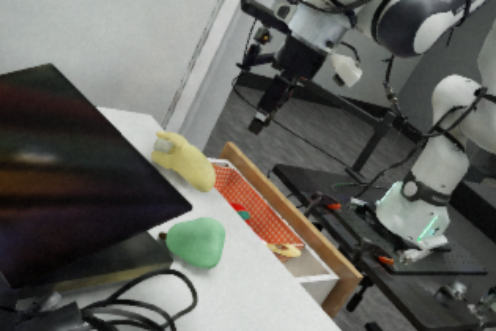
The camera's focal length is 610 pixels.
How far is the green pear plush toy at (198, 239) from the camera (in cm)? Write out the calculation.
Physical span: about 7.6 cm
Opposite edges: (175, 223), (221, 254)
Span in the image = sqrt((221 - 175)^2 + (254 - 223)^2) = 55 px
Depth = focal length * physical span / span in the image = 610 * 7.6 / 55 = 84.3 cm
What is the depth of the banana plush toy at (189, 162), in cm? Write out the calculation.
Physical span: about 12.2 cm
Opposite edges: (155, 140), (215, 180)
Span in the image = sqrt((215 - 155)^2 + (180 - 140)^2) = 72 px
Depth = focal length * physical span / span in the image = 610 * 12.2 / 72 = 103.4 cm
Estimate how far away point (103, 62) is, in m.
1.17
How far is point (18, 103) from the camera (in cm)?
83.0
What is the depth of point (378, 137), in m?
1.82
